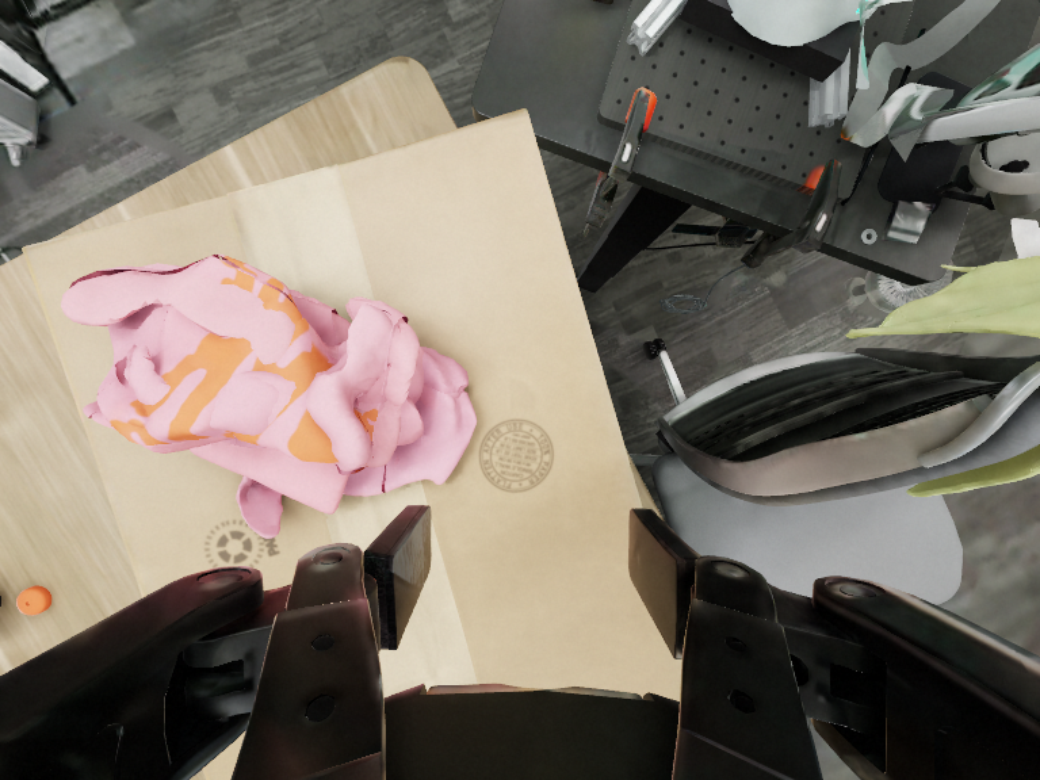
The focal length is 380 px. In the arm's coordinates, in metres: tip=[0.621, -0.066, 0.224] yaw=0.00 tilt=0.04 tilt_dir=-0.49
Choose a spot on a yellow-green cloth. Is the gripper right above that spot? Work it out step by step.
Yellow-green cloth: at (1013, 290)
Where the gripper would land: (517, 446)
Gap right in the picture ≈ 0.342 m
Gap up in the picture ≈ 0.109 m
Picture right, in the arm's axes = (cos(yaw), sin(yaw)) = (cos(0.00), sin(0.00)) = (1.000, 0.000)
Picture up, in the arm's axes = (-sin(yaw), cos(yaw)) = (0.000, 1.000)
Move = gap right × picture right + gap up × picture up = 0.342 × (1.000, 0.000) + 0.109 × (0.000, 1.000) = (0.342, 0.109) m
Goal = tip + move = (0.621, -0.066) + (0.342, 0.109) = (0.963, 0.043) m
Length of the move = √(0.342² + 0.109²) = 0.359 m
Lined up (within 0.02 m)? 0.359 ≥ 0.02, so no
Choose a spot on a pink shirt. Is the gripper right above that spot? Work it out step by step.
Pink shirt: at (295, 435)
Where the gripper would land: (517, 446)
Gap right in the picture ≈ -0.112 m
Gap up in the picture ≈ 0.020 m
Picture right, in the arm's axes = (cos(yaw), sin(yaw)) = (cos(0.00), sin(0.00)) = (1.000, 0.000)
Picture up, in the arm's axes = (-sin(yaw), cos(yaw)) = (0.000, 1.000)
Move = gap right × picture right + gap up × picture up = -0.112 × (1.000, 0.000) + 0.020 × (0.000, 1.000) = (-0.112, 0.020) m
Goal = tip + move = (0.621, -0.066) + (-0.112, 0.020) = (0.509, -0.046) m
Length of the move = √((-0.112)² + 0.020²) = 0.114 m
Lined up (within 0.02 m)? 0.114 ≥ 0.02, so no
